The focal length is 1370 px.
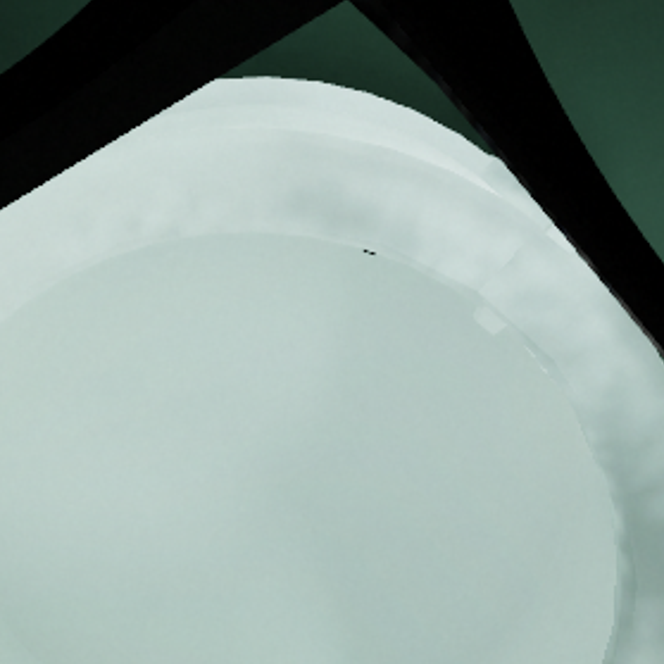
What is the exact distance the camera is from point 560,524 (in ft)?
0.410

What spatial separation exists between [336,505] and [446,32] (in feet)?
0.352

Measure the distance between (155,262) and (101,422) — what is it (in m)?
0.015

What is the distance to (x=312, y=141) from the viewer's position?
0.278 feet

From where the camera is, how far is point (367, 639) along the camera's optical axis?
0.127 metres

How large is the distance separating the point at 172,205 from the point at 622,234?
0.226ft

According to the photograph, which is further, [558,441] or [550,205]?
[558,441]

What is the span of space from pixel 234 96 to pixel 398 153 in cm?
3.5

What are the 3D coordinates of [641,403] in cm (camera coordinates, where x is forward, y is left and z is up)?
(8.9, -2.0, -0.5)

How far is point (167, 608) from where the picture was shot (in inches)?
4.94

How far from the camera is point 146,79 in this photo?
1.8cm

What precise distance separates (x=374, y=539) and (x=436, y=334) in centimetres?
2.0

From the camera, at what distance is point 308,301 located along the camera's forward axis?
0.120m

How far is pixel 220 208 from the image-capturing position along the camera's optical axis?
85 mm

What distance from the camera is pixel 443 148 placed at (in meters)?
0.118

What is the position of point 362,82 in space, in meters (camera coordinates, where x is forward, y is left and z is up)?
(0.126, -0.003, 0.023)

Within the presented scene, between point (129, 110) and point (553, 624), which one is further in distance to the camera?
point (553, 624)

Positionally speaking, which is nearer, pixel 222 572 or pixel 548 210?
pixel 548 210

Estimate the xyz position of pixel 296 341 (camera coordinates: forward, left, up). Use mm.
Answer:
(121, 3, -1)

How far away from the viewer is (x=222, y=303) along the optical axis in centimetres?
12.0
